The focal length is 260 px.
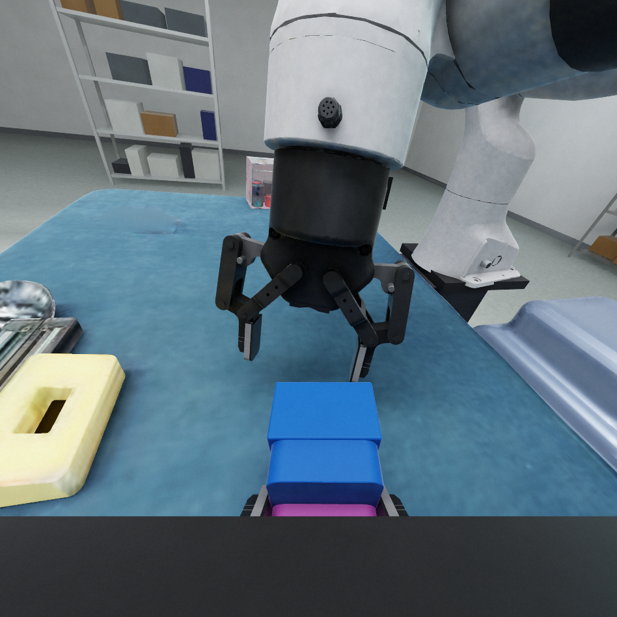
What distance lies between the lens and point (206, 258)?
1.602 ft

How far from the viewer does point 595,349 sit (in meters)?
0.356

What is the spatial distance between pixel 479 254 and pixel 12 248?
79.5 centimetres

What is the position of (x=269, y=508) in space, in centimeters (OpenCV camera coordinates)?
(-2.2, 11.3, 14.8)

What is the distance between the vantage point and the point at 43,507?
0.190m

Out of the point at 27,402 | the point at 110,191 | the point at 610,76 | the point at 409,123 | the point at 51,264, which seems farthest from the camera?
the point at 110,191

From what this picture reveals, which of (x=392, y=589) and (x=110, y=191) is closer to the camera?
(x=392, y=589)

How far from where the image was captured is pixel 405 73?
4.84 inches

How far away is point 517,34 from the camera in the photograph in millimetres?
119

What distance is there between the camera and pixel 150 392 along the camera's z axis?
267 millimetres

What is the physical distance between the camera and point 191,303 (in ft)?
1.253

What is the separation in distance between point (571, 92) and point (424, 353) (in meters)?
0.382

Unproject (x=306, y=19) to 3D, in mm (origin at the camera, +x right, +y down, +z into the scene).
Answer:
(0, -126, 115)

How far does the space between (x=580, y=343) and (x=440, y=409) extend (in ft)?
0.917

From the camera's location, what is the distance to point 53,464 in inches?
7.31

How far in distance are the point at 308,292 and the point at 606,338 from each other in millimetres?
467

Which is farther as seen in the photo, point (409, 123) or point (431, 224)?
point (431, 224)
